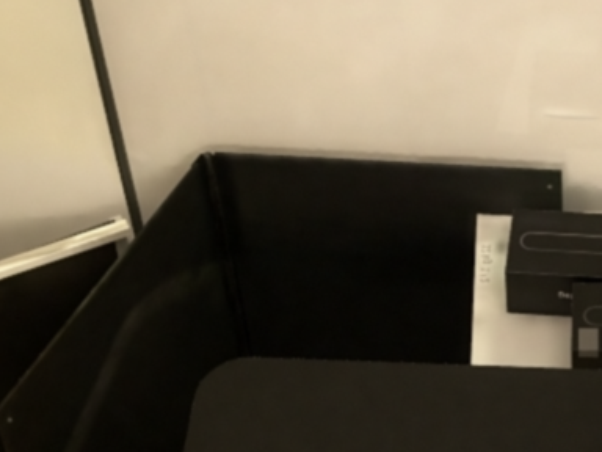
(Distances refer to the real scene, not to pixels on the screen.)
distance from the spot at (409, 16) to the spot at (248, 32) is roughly 0.7 feet
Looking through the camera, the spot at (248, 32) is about 8.2 feet away.
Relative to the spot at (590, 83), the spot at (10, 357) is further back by 1.3 feet.
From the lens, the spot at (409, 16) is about 8.0 feet away.
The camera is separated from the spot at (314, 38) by 8.1 feet.
